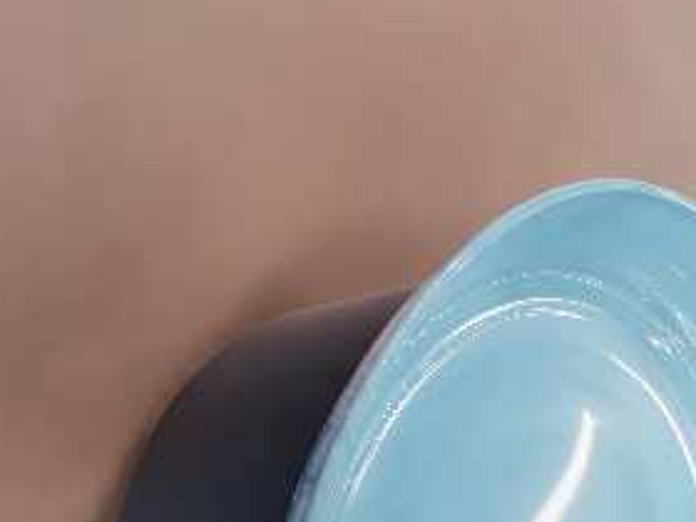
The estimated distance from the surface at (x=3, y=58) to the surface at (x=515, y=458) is 16.4 centimeters.
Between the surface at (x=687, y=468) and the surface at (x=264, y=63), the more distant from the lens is the surface at (x=264, y=63).
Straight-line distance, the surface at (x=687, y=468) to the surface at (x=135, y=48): 20.0 centimeters.
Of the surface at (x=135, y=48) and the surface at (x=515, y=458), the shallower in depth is the surface at (x=515, y=458).
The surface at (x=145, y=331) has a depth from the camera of 19.2 centimeters.
